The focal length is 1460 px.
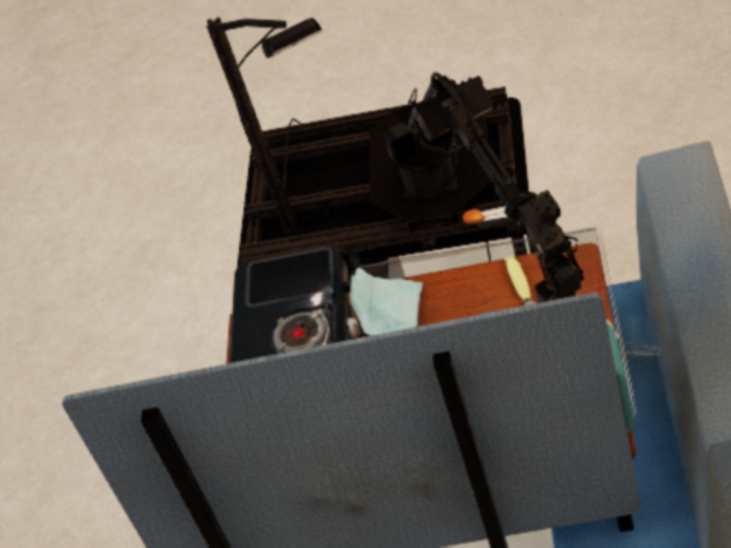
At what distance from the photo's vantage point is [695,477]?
1.944 m

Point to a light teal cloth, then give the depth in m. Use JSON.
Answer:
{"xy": [381, 300], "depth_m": 2.228}

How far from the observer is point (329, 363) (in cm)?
176.9

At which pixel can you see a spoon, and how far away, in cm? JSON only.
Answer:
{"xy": [515, 268], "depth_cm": 219.5}

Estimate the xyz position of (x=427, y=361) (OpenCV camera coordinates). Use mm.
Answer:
(75, 107, 1773)

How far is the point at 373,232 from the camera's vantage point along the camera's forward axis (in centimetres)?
236.4

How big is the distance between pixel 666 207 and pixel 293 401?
66.6cm

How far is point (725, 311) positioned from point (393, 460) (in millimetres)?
481

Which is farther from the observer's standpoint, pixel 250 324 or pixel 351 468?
pixel 250 324

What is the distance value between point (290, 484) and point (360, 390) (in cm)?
20.5

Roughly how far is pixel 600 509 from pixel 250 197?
2.980 ft

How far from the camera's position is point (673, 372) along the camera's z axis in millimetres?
2049

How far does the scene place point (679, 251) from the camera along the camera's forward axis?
2053 millimetres

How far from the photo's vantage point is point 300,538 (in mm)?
2009

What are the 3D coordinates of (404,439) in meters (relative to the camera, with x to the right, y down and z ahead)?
(0.050, 0.212, 1.872)

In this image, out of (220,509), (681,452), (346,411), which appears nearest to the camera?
(346,411)

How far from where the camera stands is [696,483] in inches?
76.20

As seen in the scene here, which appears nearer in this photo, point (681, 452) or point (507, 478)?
point (507, 478)

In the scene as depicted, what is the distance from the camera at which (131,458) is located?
188.1 cm
